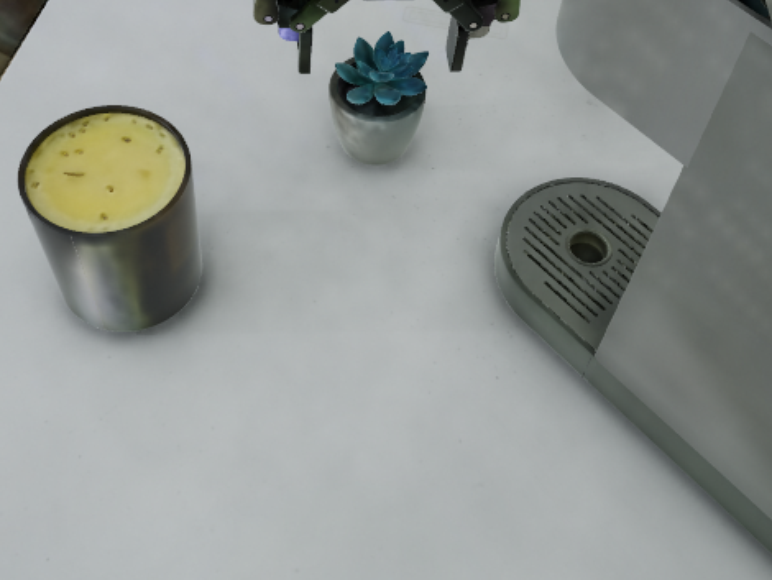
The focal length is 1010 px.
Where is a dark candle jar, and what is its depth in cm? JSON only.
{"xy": [137, 181], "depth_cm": 53.1}
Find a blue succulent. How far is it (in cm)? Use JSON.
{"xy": [362, 101], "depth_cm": 61.4}
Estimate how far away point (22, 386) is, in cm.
56.2
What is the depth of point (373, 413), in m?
0.561
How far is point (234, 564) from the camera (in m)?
0.508
